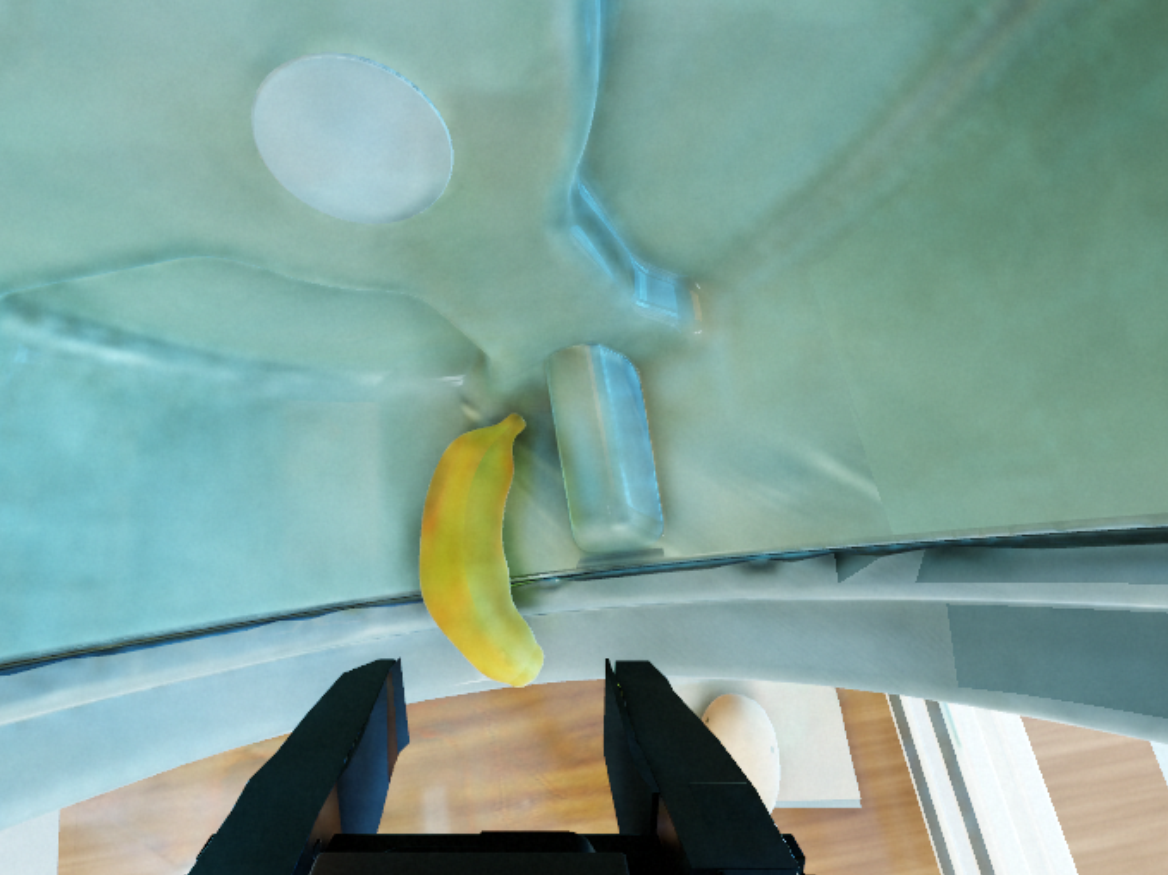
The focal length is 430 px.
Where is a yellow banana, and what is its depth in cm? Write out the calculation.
Location: (480, 459)
Edge pixels: (467, 433), (485, 677)
Size in the image = sqrt((485 - 467)**2 + (677 - 433)**2) = 245 px
Actual size ~ 7.9 cm
Distance = focal length * actual size / size in the image = 430 * 7.9 / 245 = 13.9 cm
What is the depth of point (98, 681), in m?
0.112
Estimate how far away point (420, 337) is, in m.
0.152
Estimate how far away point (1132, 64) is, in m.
0.061
